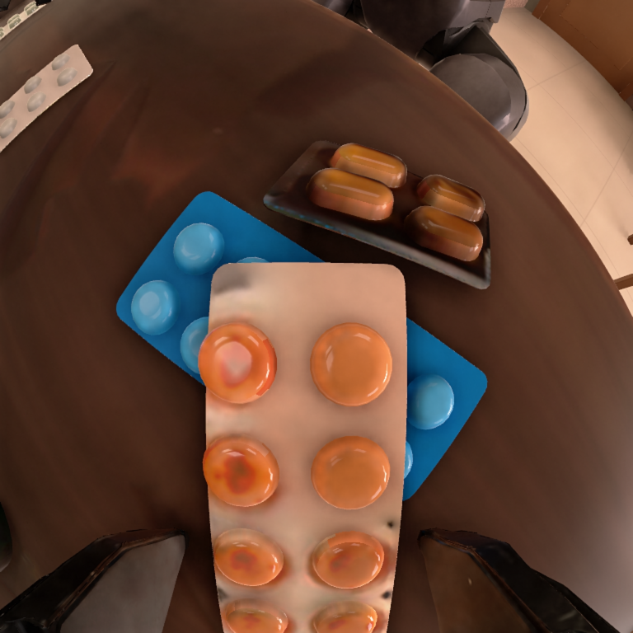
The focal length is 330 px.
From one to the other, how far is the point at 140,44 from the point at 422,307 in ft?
0.53

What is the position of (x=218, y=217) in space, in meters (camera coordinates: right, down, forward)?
(-0.026, -0.026, 0.079)

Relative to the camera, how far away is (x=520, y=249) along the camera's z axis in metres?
0.09

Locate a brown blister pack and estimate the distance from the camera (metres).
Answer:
(366, 208), 0.068 metres

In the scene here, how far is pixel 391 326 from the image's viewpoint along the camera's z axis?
6.9cm

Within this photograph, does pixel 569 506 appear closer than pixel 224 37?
Yes

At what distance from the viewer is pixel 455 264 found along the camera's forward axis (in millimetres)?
69

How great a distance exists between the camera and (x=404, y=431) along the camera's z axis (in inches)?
2.62

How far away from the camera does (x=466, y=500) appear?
0.240 feet

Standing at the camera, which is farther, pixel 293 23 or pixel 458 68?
pixel 458 68

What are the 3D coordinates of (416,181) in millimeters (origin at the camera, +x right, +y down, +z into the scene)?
(28, -37, 82)

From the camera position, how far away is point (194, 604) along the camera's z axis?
0.06m

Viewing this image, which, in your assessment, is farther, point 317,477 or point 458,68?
point 458,68

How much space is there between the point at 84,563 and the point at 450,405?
81mm

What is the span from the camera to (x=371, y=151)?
0.08 metres

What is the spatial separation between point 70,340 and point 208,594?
8.2cm

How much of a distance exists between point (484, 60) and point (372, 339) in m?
0.28

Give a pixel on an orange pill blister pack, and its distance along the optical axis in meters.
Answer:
(342, 443), 0.064 meters

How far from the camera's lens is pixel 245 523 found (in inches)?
2.51

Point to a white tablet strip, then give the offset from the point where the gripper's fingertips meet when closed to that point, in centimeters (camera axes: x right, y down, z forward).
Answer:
(63,79), offset (-10.9, -16.2, 1.7)
